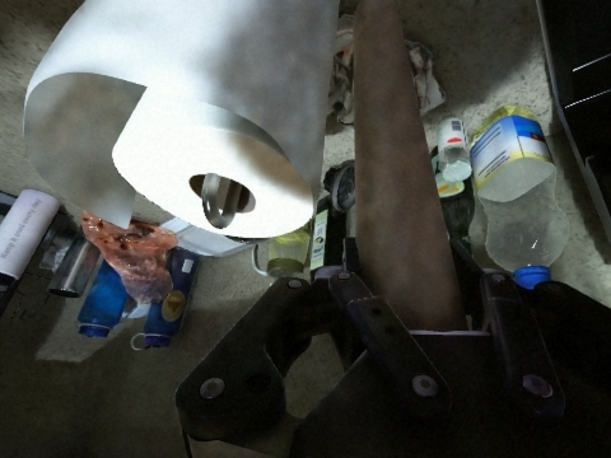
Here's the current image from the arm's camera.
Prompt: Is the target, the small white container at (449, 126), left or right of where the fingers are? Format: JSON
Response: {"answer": "right"}

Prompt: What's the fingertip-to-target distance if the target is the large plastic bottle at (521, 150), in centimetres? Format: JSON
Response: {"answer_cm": 35.7}

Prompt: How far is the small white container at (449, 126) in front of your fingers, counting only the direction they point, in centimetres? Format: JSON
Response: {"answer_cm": 35.4}

